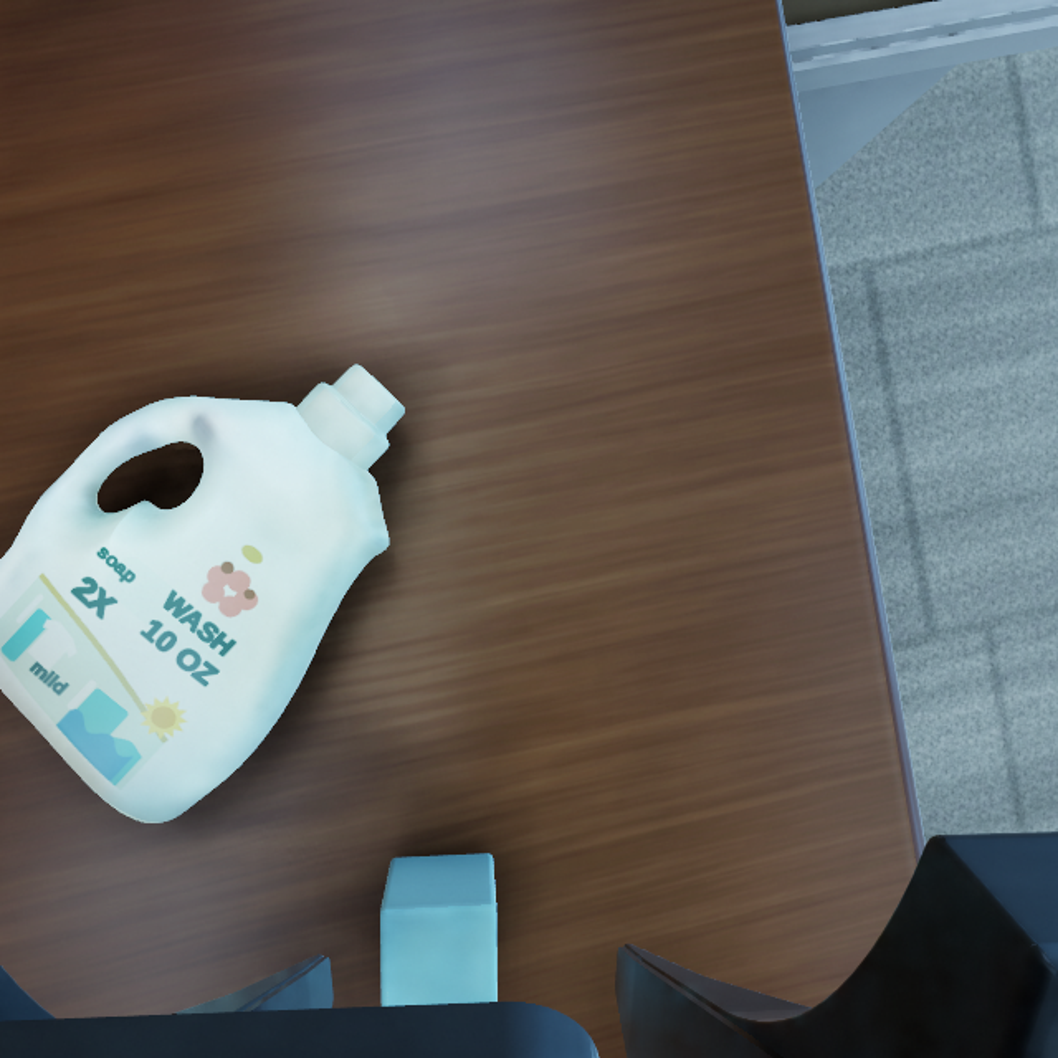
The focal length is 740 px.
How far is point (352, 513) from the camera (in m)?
0.14
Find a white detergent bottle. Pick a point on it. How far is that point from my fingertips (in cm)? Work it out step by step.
Where the fingertips would meet: at (475, 969), depth ~ 14.2 cm
White detergent bottle: at (128, 700), depth ~ 13.6 cm
Forward = object depth - fingertip depth = 13.6 - 14.2 = -0.6 cm
Right of the fingertips ~ -6.4 cm
Down from the fingertips ~ -5.4 cm
Total distance = sqrt(forward**2 + right**2 + down**2) = sqrt((-0.6)**2 + (-6.4)**2 + (-5.4)**2) = 8.4 cm
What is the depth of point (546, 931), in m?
0.18
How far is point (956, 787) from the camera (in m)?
1.00
